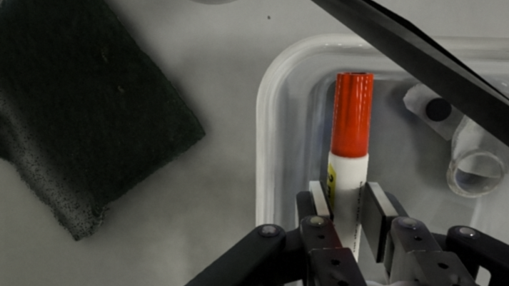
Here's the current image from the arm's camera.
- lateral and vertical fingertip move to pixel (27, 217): left 22.3 centimetres, down 5.2 centimetres
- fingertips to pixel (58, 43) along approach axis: 3.6 centimetres
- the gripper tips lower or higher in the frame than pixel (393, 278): higher
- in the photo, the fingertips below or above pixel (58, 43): below
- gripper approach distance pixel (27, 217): 6.8 centimetres
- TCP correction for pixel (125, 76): left 11.2 centimetres, up 5.6 centimetres
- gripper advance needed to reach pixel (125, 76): 2.9 centimetres
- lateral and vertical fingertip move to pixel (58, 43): left 14.8 centimetres, up 7.2 centimetres
